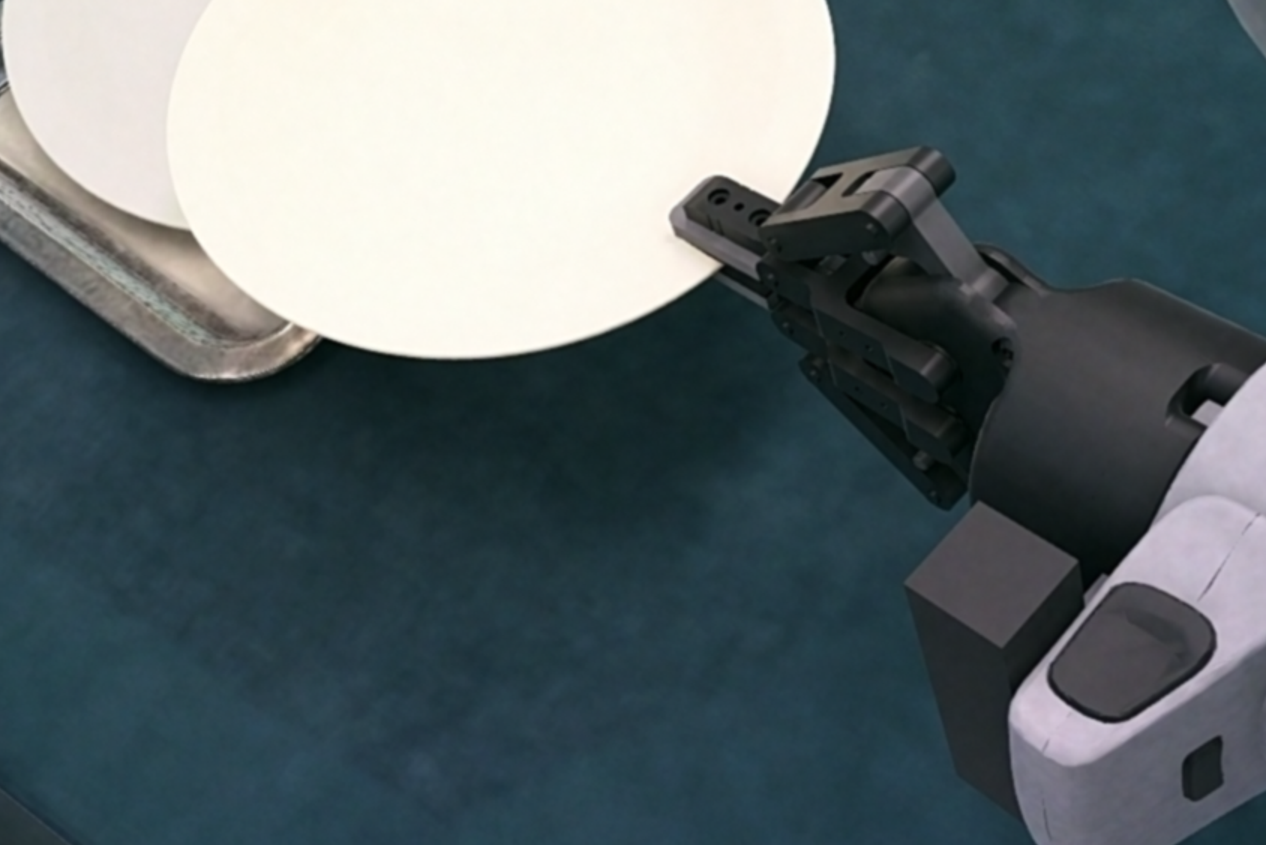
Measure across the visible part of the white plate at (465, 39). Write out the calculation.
True span ≈ 21.0 cm
Edges: (172, 182), (830, 18)
Apparent span = √((830 − 172)² + (182 − 18)²) = 678 px
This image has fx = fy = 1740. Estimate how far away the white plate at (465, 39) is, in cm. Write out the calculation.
Depth = focal length × true span ÷ apparent span = 1740 × 21.0 ÷ 678 = 53.9 cm
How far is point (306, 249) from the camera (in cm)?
52.1
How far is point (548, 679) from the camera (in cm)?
53.1
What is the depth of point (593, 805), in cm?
51.2
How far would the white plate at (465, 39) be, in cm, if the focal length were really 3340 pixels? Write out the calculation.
Depth = focal length × true span ÷ apparent span = 3340 × 21.0 ÷ 678 = 103.5 cm
